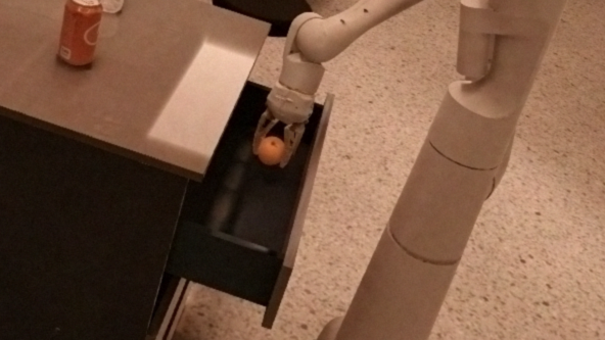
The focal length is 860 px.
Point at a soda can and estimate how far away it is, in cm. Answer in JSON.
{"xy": [79, 43], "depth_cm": 150.8}
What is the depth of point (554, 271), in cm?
279.8
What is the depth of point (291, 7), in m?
2.83
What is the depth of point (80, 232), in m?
1.45
